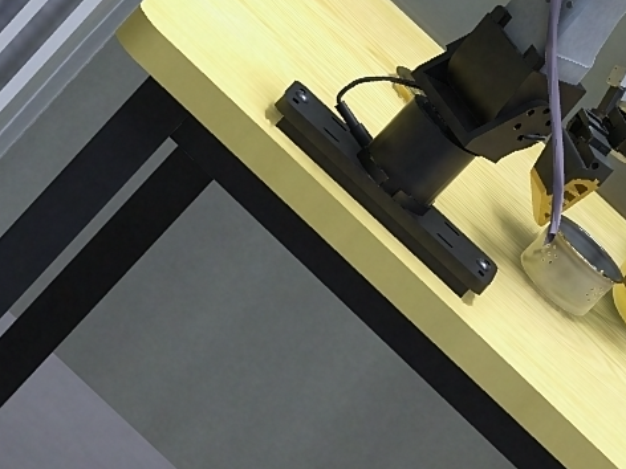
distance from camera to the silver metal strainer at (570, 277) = 3.83 m
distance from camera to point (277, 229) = 3.71 m
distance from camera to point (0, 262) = 3.74 m
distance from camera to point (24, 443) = 5.11 m
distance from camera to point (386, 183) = 3.66 m
